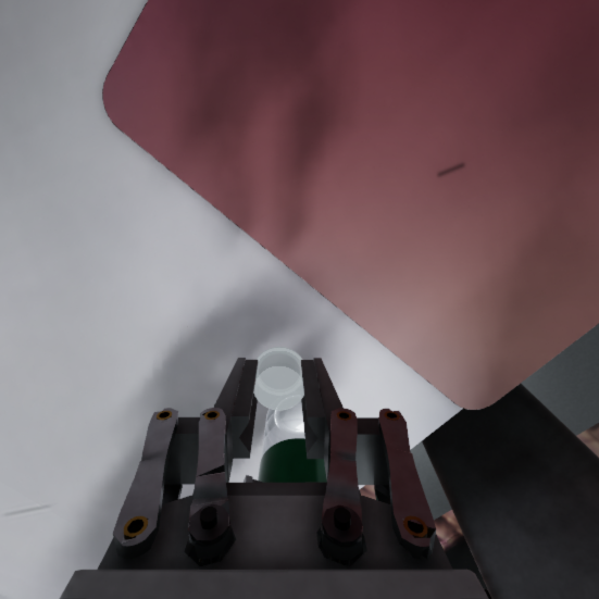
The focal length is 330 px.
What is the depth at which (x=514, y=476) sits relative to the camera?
0.331 meters

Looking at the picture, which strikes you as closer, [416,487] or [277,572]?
[277,572]

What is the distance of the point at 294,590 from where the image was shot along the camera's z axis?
72mm

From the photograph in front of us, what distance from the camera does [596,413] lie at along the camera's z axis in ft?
2.278

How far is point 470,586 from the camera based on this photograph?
7.4 centimetres

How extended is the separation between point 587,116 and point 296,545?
29.5 centimetres

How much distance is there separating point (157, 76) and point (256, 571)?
0.875ft

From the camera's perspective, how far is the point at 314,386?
0.555 ft

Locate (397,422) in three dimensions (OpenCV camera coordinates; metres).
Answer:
(0.038, 0.048, 0.134)

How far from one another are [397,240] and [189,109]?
177 mm

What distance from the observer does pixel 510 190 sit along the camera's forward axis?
23.8 centimetres

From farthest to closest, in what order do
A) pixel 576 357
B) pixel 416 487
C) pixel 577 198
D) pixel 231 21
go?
pixel 576 357 → pixel 577 198 → pixel 231 21 → pixel 416 487

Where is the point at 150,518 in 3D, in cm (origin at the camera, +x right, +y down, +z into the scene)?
(-4.0, 5.9, 9.0)

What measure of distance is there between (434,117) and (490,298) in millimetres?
142

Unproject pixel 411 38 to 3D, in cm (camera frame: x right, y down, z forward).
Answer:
(7.0, -16.6, 20.5)

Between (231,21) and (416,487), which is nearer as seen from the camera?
(416,487)

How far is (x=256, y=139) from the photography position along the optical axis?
0.226 meters

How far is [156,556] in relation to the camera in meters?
0.085

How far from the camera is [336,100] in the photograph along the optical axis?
21.8 centimetres

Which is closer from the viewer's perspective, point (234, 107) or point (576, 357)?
point (234, 107)

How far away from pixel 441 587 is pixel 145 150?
270 mm

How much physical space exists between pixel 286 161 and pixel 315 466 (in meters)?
0.211

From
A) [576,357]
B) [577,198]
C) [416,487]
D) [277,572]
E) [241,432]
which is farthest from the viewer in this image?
[576,357]
